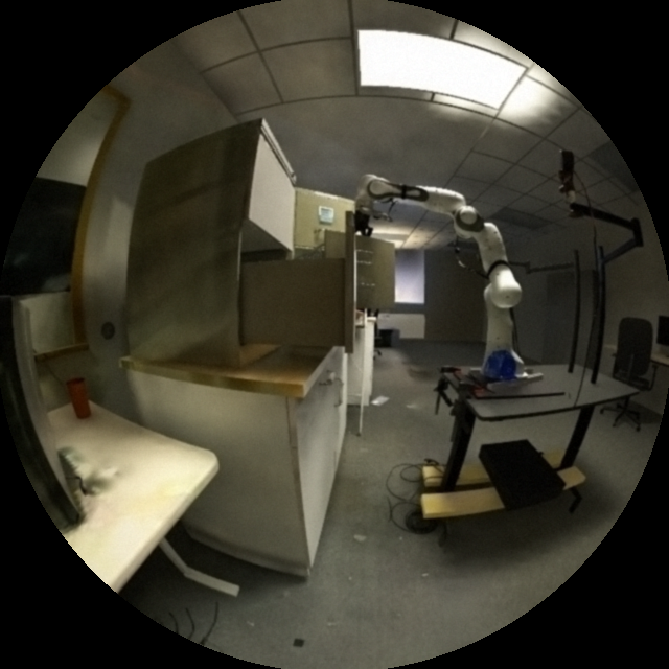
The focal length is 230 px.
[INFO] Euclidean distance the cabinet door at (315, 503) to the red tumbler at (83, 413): 33 in.
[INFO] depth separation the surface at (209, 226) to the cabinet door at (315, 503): 6 in.
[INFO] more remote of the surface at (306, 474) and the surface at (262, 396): The surface at (306, 474).
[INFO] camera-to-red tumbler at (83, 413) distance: 16 in.
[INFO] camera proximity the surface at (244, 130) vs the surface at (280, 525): The surface at (244, 130).
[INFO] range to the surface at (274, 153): 23 in.
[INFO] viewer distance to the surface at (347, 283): 18 in.
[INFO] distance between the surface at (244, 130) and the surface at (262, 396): 28 in.
